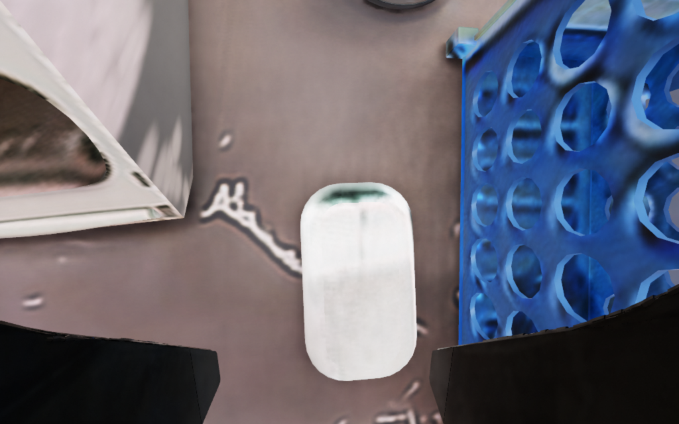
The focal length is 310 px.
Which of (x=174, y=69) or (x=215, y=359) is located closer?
(x=215, y=359)

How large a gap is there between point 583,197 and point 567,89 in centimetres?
11.2

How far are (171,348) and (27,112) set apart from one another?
153 mm

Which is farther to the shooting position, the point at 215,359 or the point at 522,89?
the point at 522,89

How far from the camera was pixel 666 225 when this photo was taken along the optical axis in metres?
0.148

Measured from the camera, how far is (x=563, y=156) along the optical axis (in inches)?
4.28

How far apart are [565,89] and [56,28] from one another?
0.159 m

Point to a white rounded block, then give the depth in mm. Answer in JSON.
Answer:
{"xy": [343, 332], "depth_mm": 157}

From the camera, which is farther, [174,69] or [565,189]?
[565,189]

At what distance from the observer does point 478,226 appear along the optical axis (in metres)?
0.164

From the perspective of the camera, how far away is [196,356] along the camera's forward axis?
81 mm

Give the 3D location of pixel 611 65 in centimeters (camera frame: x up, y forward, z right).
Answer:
(4.3, 9.1, 8.1)

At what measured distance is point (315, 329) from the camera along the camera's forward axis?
0.514ft

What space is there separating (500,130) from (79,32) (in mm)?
164

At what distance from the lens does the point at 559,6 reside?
0.364ft

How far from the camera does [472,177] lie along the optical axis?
171 millimetres

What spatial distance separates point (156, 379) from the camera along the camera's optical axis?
6.4 cm

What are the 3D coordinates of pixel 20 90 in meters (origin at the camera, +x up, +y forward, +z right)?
(0.059, 0.150, -0.155)
